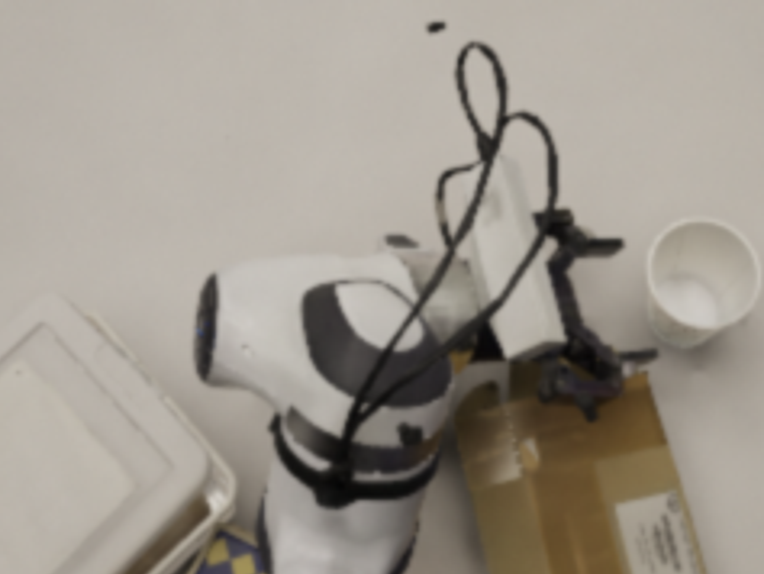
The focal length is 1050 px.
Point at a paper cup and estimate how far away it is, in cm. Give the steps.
Position in the image: (720, 282)
Endpoints: (704, 219), (704, 341)
Apparent size = 341 - 219 = 122 px
True size ≈ 9.5 cm
Distance = focal length * true size / apparent size = 1050 * 9.5 / 122 = 81.8 cm
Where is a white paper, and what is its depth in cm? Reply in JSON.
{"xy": [4, 478], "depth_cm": 74.3}
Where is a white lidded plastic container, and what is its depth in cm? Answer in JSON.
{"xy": [224, 491], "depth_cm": 85.5}
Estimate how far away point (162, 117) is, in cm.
99.7
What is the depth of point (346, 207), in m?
0.954
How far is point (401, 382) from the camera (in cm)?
52.1
